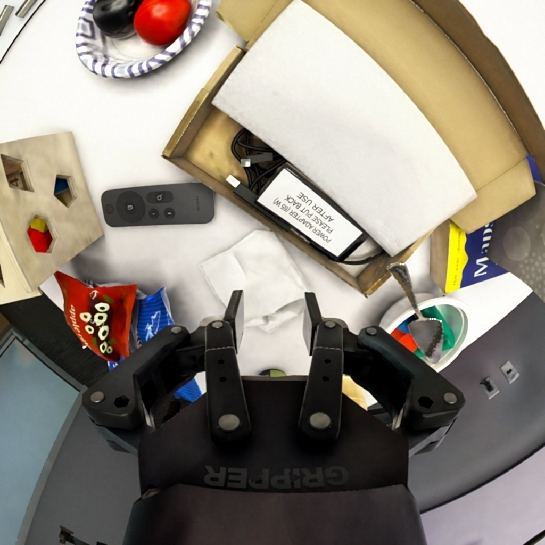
the wooden toy box @ [18, 216] → the metal serving utensil @ [431, 335] length ... 47.7cm
farther from camera (the metal serving utensil @ [431, 335] vs the point at [412, 368]) ... the metal serving utensil @ [431, 335]
farther of the remote @ [142, 207] and the point at [327, 390] ... the remote @ [142, 207]
depth reading for the wooden toy box @ [18, 216] ... 16.4cm
